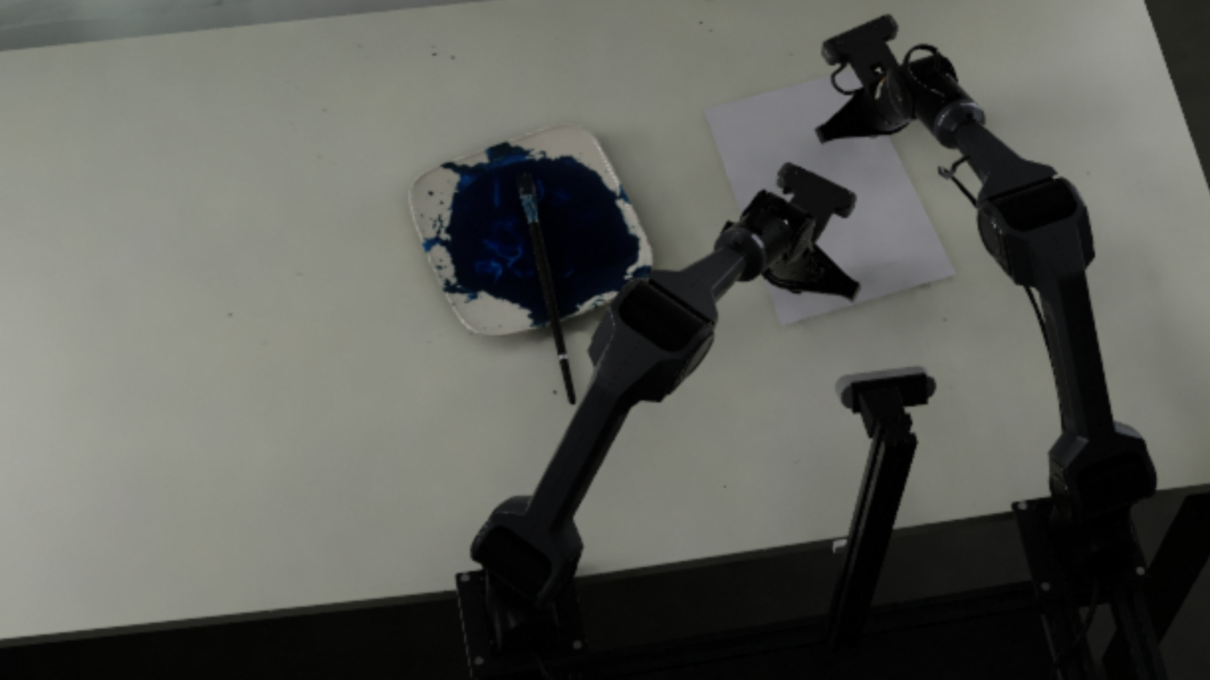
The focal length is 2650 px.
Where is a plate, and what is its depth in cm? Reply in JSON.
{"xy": [605, 254], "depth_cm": 301.2}
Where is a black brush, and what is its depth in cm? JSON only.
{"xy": [550, 298], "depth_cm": 296.4}
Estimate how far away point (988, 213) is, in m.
2.657
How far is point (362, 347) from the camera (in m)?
2.971
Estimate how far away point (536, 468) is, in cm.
289.6
